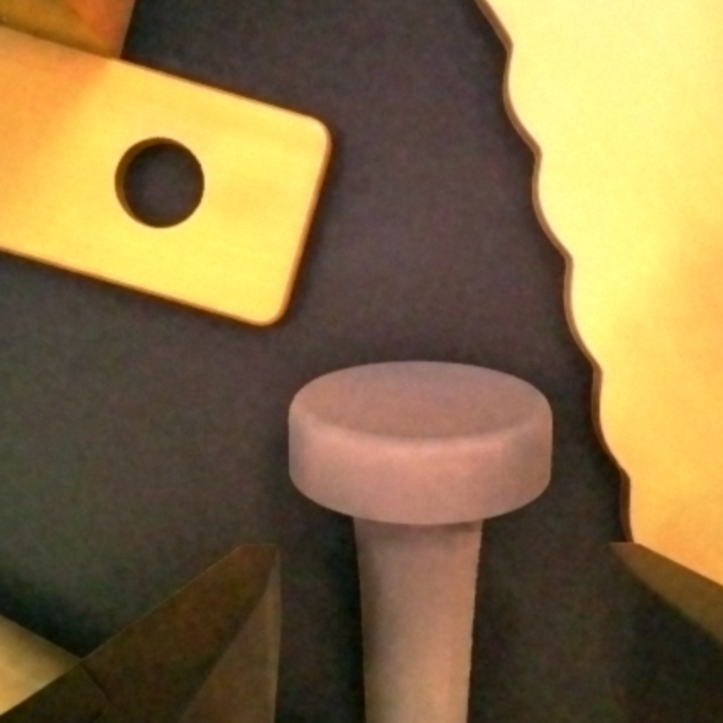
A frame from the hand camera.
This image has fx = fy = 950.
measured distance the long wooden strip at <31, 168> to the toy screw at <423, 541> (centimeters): 7.3
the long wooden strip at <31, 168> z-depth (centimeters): 13.0
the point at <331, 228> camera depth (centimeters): 13.6
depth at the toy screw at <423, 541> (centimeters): 11.6
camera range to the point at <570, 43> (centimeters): 12.9
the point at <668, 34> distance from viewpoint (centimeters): 12.9
